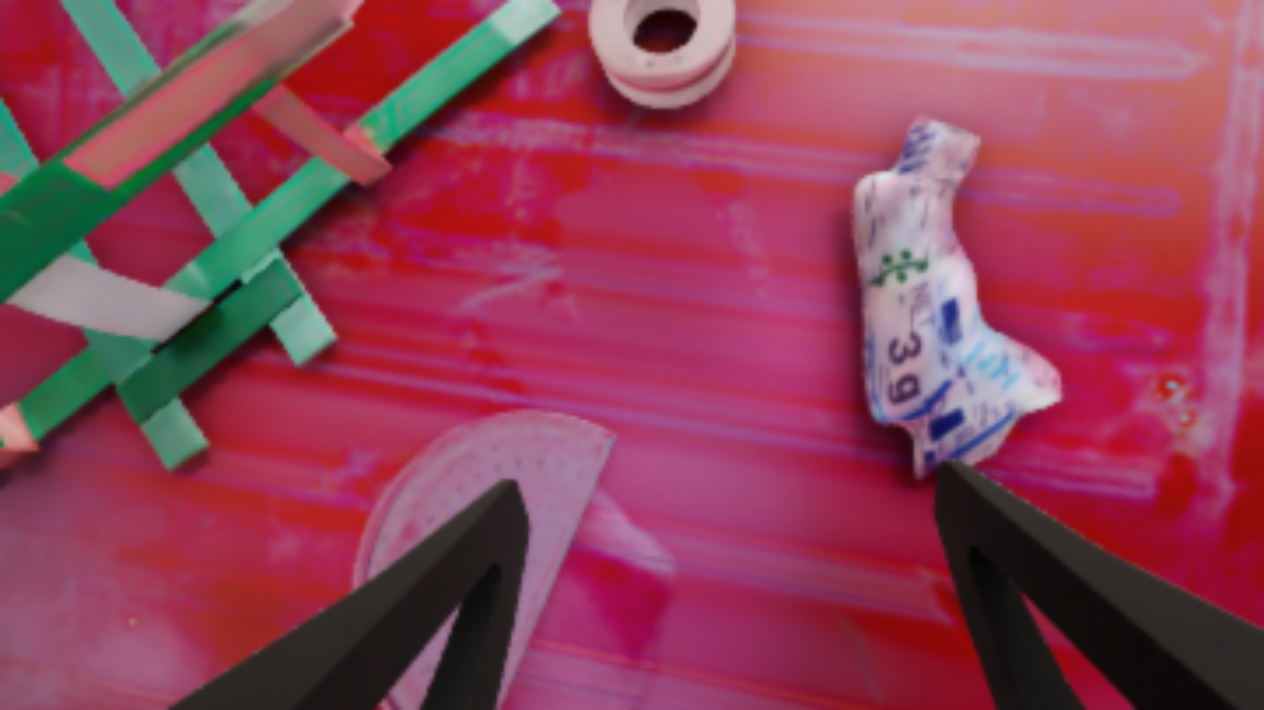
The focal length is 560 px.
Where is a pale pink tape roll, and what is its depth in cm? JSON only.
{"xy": [681, 71], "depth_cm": 15.8}
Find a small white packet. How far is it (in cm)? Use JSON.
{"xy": [912, 306], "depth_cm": 14.5}
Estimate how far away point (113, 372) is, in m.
0.17
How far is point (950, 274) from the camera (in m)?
0.14
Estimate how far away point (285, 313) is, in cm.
17.3
